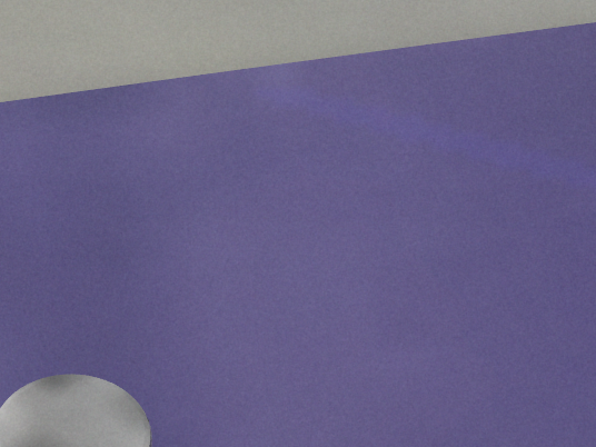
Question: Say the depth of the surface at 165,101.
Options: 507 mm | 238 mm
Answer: 507 mm

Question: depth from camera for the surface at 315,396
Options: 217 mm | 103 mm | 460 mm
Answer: 460 mm

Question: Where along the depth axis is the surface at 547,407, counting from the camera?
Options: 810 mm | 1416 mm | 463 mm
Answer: 463 mm

